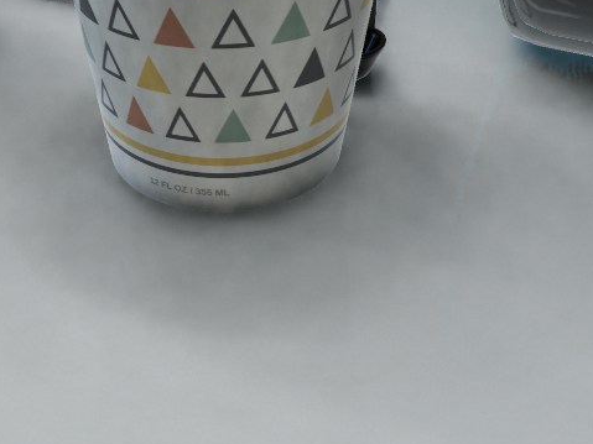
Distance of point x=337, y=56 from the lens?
approx. 192 mm
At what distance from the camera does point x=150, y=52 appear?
approx. 180 mm
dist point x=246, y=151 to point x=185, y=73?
approx. 24 mm
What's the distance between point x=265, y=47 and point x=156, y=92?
approx. 25 mm
